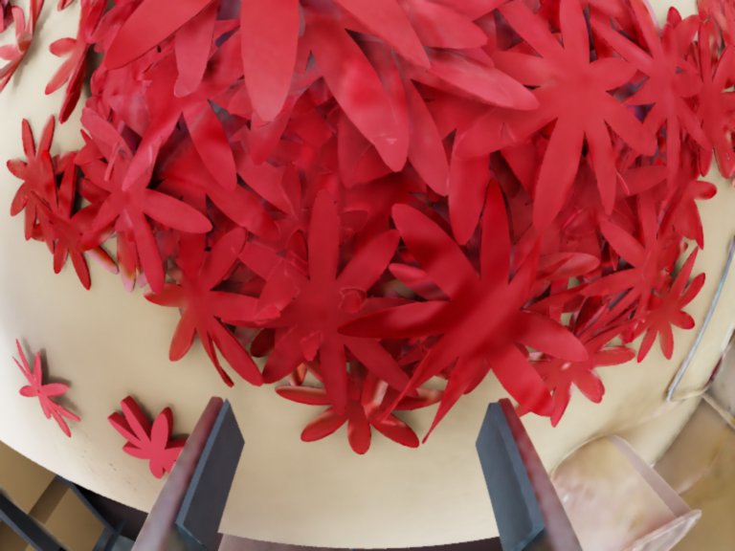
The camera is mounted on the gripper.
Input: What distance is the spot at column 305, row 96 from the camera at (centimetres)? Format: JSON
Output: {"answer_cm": 6.9}
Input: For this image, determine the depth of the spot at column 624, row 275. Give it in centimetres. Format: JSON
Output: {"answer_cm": 9.2}
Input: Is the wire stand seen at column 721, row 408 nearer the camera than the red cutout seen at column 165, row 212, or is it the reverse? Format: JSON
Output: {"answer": "red cutout"}
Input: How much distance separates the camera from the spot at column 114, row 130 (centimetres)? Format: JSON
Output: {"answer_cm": 6.5}
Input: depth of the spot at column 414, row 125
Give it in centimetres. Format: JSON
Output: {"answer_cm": 6.3}
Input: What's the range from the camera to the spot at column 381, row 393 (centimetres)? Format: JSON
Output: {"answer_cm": 11.5}
